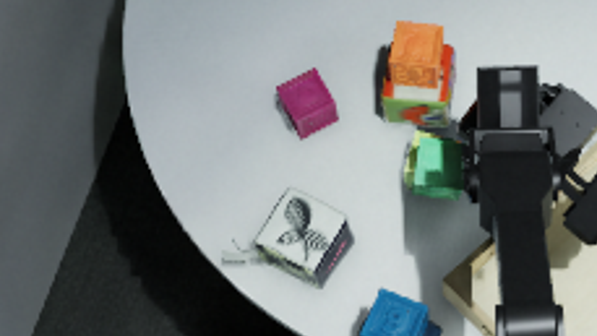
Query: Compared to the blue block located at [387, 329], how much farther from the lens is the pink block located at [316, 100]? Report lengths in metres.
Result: 0.21 m
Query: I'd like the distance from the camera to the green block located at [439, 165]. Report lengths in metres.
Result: 1.26 m
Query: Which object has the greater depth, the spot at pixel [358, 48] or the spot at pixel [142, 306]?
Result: The spot at pixel [142, 306]
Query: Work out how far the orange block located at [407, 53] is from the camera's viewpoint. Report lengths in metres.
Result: 1.28 m
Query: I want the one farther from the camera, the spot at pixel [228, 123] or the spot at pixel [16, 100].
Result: The spot at pixel [16, 100]
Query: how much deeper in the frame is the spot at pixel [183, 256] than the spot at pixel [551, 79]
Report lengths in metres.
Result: 0.77 m
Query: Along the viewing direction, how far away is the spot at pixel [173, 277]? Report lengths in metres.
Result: 2.15 m
